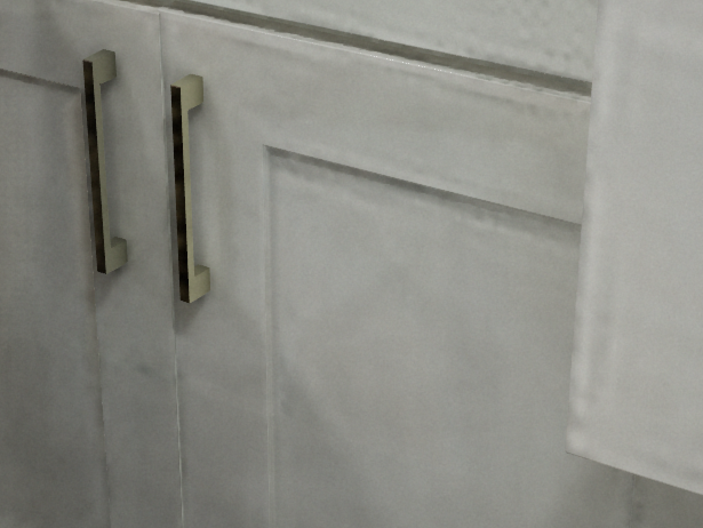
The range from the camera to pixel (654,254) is 549 millimeters.
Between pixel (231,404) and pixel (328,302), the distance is 123 millimeters.
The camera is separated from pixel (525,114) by 946 millimeters.
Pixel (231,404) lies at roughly 1156 millimeters from the camera.
